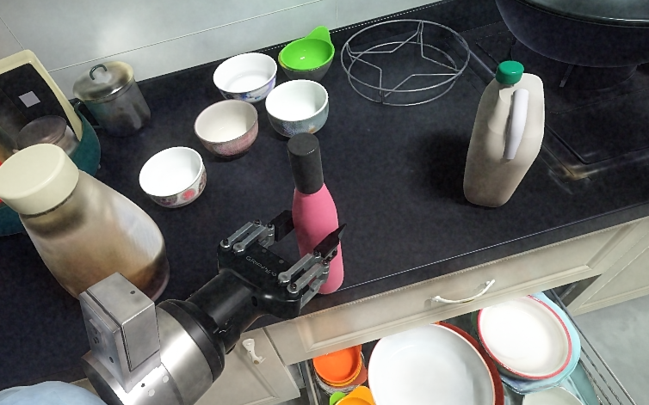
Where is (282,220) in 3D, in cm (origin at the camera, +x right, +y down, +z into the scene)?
(-4.4, 1.8, 39.2)

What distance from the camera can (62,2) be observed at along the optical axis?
0.62 m

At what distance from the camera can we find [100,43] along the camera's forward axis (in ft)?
2.28

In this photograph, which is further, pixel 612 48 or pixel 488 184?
pixel 612 48

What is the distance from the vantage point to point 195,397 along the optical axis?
26.1cm

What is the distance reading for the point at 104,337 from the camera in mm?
206

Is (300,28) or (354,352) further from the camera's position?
(354,352)

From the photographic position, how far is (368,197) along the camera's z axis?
0.62 meters

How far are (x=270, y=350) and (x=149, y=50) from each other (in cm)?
62.3

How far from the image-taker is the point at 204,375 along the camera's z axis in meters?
0.26

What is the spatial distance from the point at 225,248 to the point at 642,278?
1.10 meters

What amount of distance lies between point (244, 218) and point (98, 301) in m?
0.41

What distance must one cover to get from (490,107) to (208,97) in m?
0.55

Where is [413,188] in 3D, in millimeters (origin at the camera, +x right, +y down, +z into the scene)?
(135, -22, 625)

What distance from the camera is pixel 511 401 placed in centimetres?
93.2

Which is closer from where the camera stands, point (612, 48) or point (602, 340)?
point (612, 48)

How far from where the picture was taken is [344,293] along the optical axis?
542 millimetres

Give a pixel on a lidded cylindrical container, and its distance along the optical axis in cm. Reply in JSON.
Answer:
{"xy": [99, 85], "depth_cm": 66.1}
